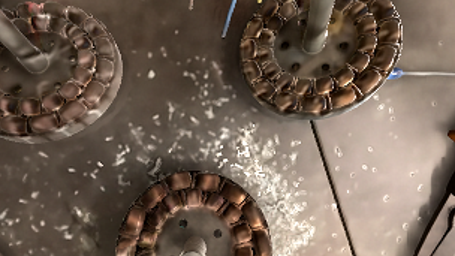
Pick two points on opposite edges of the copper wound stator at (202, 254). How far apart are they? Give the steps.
Real span: about 13.2 cm
Opposite edges: (115, 254), (272, 254)
Apparent span = 272 - 115 = 157 px
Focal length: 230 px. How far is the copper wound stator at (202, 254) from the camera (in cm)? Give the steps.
Depth = focal length * real span / apparent span = 230 * 13.2 / 157 = 19.3 cm
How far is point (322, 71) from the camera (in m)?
0.203
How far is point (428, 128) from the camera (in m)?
0.253
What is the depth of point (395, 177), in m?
0.252
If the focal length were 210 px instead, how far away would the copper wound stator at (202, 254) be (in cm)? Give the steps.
Depth = focal length * real span / apparent span = 210 * 13.2 / 157 = 17.7 cm
